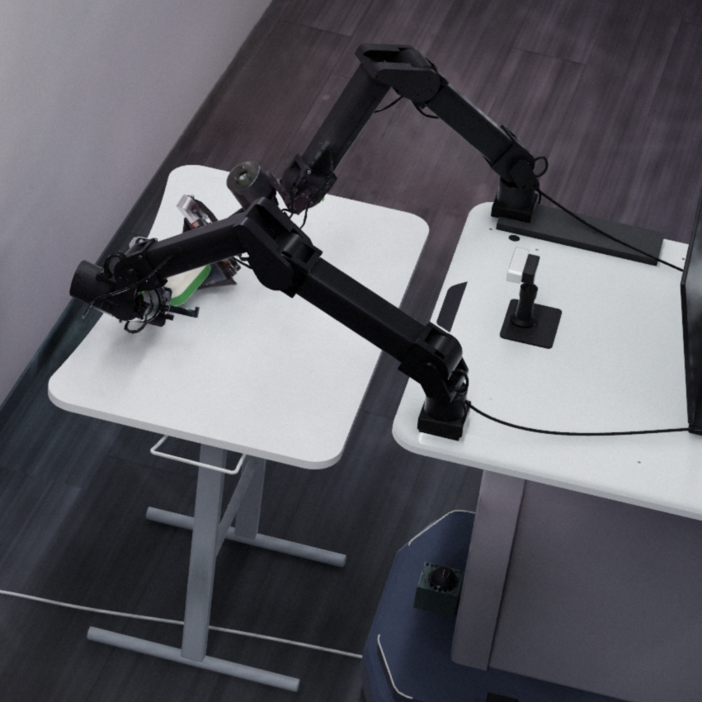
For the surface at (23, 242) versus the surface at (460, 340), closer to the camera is the surface at (460, 340).
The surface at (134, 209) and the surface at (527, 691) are 166 centimetres apart.
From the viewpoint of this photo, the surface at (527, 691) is 397 centimetres away.
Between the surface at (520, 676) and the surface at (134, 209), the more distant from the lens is the surface at (134, 209).
